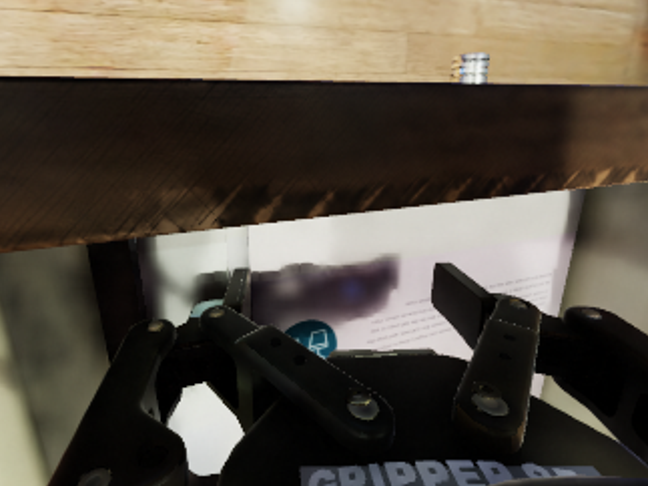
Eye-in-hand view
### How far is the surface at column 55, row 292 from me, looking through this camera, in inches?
3.6 inches

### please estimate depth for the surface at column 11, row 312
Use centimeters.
6.7 centimeters

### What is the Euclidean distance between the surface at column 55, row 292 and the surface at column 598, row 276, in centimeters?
28.1 centimeters

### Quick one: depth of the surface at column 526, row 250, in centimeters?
22.2 centimeters

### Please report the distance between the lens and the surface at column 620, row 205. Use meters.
0.214 meters

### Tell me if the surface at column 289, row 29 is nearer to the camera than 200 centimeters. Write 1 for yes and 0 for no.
1

